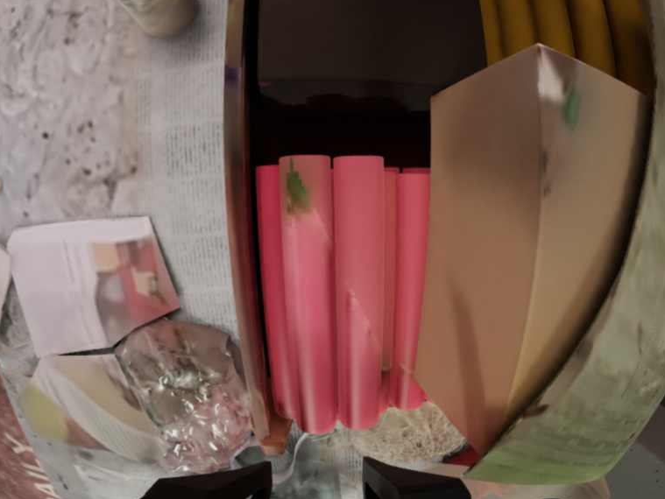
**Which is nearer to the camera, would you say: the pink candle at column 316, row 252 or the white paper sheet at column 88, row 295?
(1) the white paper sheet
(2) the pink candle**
(2)

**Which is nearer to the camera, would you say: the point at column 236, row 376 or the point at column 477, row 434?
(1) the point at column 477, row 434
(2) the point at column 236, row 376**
(1)

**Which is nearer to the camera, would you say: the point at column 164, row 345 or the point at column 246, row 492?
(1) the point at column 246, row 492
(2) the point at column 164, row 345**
(1)

